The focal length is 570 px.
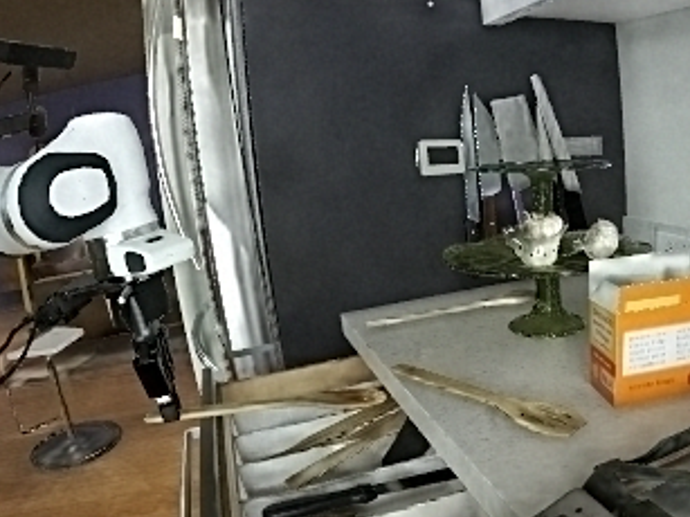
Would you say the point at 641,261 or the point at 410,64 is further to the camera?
the point at 410,64

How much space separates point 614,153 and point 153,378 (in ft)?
3.21

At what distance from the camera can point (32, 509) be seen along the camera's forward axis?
2041 millimetres

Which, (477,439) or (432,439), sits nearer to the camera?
(477,439)

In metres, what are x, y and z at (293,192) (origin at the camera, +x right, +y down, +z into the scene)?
(-0.089, -0.113, 0.972)

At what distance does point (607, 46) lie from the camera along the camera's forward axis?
1051mm

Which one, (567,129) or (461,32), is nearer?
(461,32)

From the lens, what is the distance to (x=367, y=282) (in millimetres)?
1024

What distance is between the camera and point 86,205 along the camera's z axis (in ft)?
1.72

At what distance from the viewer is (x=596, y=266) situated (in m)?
0.58

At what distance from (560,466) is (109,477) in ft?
7.62

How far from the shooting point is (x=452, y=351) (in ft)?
2.51

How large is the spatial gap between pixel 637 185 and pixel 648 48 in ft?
0.96

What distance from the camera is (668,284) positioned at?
1.664 feet

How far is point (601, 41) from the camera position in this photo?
1.05m

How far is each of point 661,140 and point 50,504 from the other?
8.225 ft

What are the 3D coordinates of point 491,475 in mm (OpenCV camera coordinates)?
(124, 188, 461)
